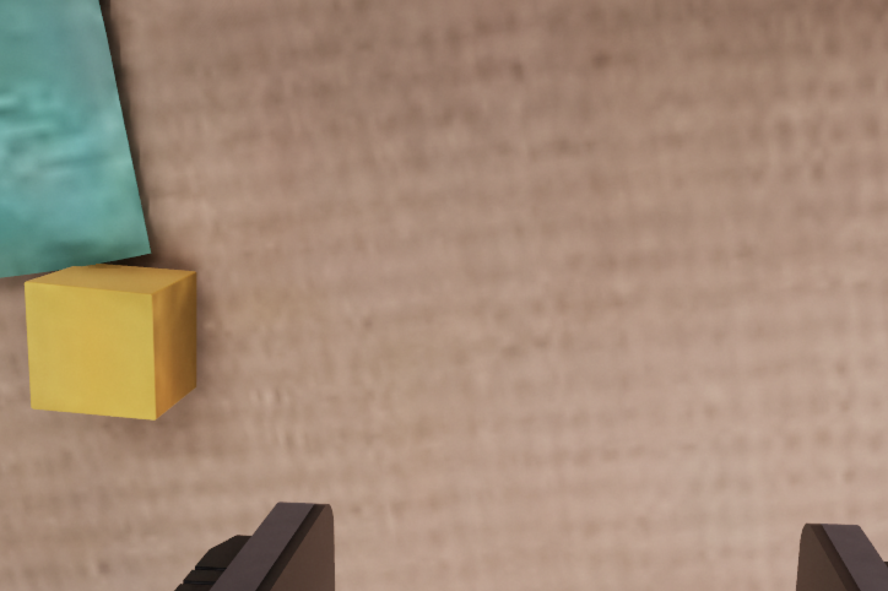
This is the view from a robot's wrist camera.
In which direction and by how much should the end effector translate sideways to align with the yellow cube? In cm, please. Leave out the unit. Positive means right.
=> -12.4
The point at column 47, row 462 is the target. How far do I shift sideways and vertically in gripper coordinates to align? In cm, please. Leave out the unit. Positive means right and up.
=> [-16.1, -4.4]
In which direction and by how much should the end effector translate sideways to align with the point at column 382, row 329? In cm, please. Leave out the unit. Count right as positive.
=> -5.6
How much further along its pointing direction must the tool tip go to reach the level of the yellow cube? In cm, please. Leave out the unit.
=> 13.8
